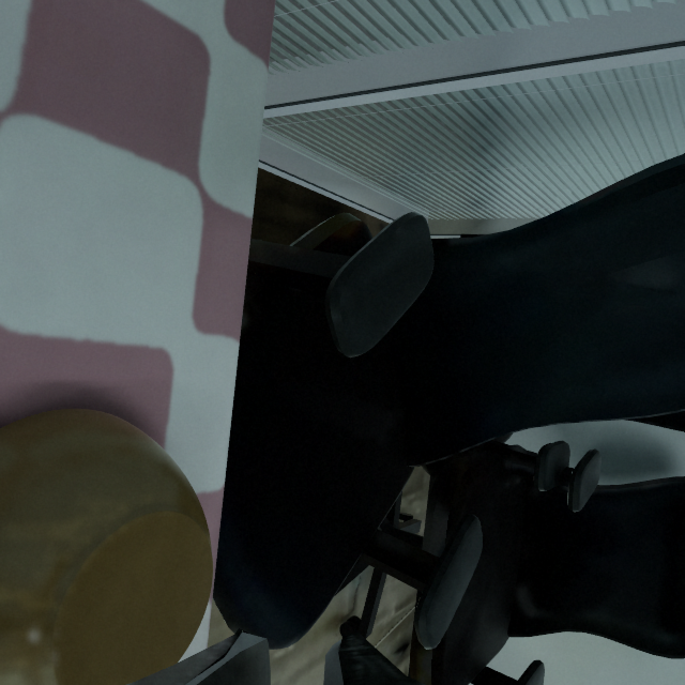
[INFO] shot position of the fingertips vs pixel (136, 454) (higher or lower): Lower.
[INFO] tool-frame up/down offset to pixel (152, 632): Down: 95 mm.
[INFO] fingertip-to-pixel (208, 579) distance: 150 mm.
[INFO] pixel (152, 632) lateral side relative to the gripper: Left.
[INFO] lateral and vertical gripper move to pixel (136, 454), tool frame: Left: 68 mm; down: 45 mm.
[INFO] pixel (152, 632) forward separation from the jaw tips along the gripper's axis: 85 mm.
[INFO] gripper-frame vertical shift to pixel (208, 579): Down: 94 mm.
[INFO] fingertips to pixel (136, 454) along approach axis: 120 mm.
